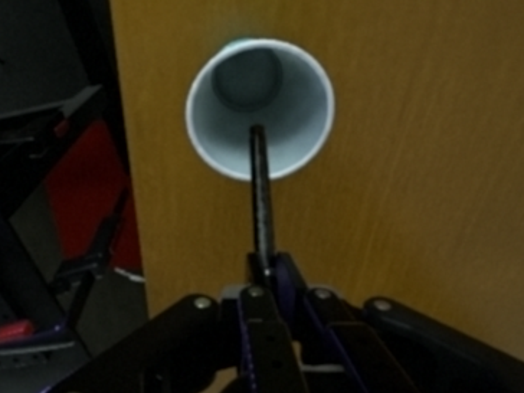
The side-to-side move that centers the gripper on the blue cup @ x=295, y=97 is 1.8 inches right.
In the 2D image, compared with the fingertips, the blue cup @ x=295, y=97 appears higher.
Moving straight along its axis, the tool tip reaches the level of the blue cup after 5.4 inches.
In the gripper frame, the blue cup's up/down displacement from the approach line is 3.4 inches up.
